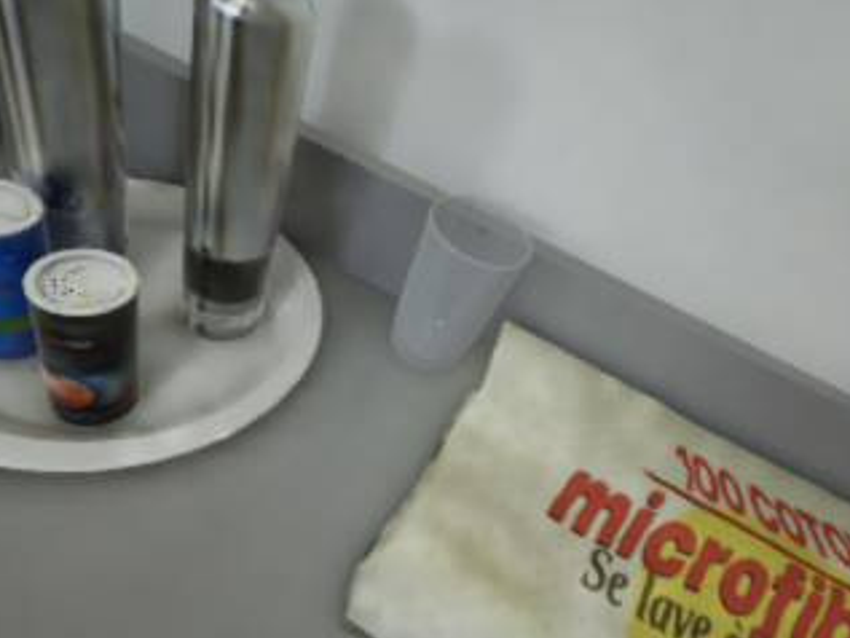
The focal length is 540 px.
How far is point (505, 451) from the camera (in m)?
0.354
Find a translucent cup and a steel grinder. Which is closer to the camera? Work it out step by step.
Translucent cup: at (454, 314), depth ~ 35.2 cm
Steel grinder: at (231, 285), depth ~ 31.5 cm
Depths: 31.5 < 35.2
Answer: steel grinder
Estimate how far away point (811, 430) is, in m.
0.434
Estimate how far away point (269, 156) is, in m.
0.266
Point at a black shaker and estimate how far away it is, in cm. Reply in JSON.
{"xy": [81, 371], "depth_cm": 25.0}
